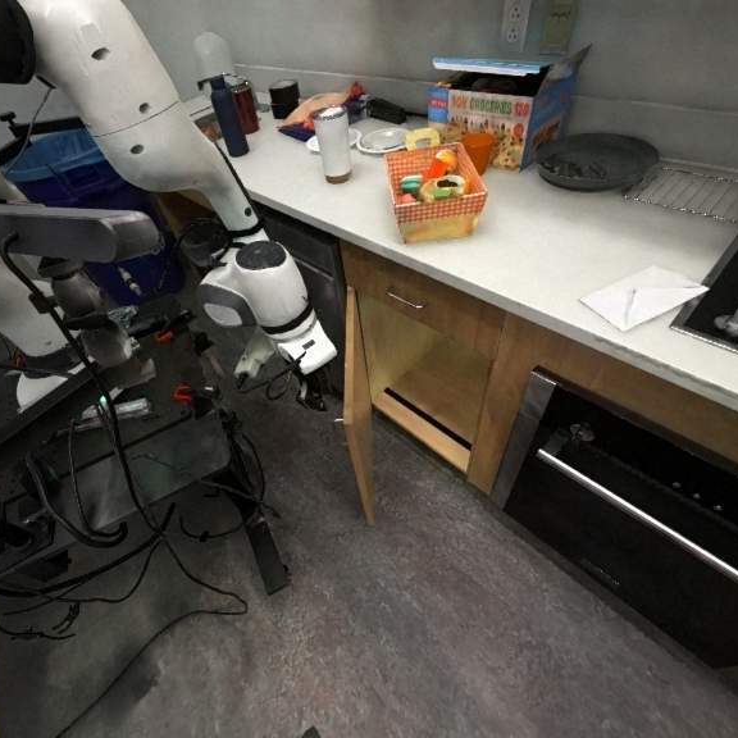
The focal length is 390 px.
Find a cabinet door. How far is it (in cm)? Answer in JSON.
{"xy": [352, 346], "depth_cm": 93.3}
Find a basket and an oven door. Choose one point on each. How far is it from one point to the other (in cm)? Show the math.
Basket: at (449, 219), depth ≈ 78.2 cm
Oven door: at (638, 554), depth ≈ 82.6 cm
Offset in the image plane ≈ 79.7 cm
Depth offset = 82.6 − 78.2 = 4.4 cm
Total distance = √(offset in the image plane² + depth offset²) = √(79.7² + 4.4²) = 79.8 cm
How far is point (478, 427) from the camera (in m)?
1.067
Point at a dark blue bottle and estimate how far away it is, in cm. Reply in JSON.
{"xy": [233, 142], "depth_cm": 129.2}
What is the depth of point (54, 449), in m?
0.772
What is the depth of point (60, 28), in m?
0.369
